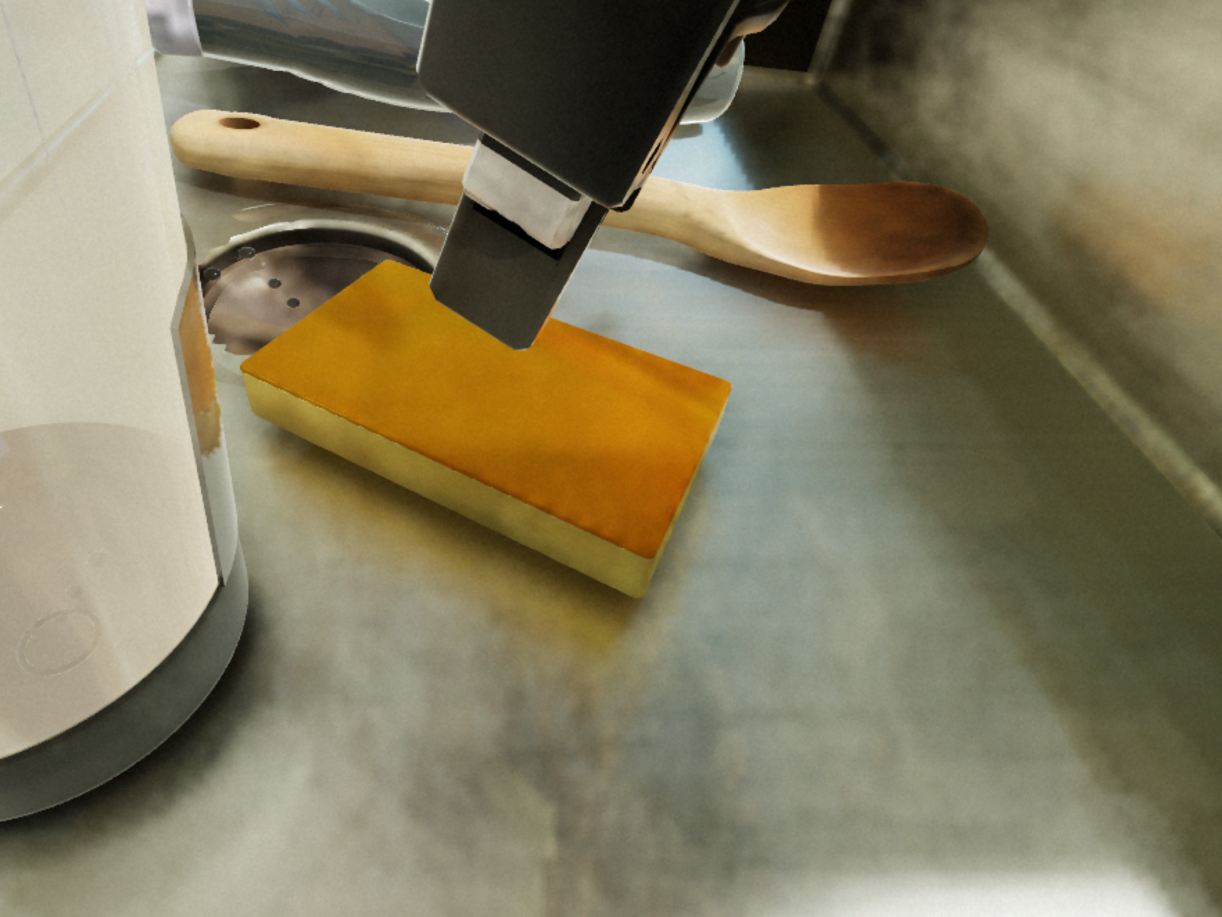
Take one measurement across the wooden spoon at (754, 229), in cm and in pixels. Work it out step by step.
True span: about 14.2 cm
Edges: (609, 226), (988, 236)
Span in the image = sqrt((988 - 609)^2 + (236 - 226)^2) = 379 px
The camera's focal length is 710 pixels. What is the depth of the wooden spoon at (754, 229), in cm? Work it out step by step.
Distance = focal length * true span / span in the image = 710 * 14.2 / 379 = 26.6 cm
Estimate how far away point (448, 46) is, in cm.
7.3
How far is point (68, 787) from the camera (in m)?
0.118
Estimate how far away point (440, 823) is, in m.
0.129
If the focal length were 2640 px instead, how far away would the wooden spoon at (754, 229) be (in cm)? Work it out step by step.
Distance = focal length * true span / span in the image = 2640 * 14.2 / 379 = 98.9 cm
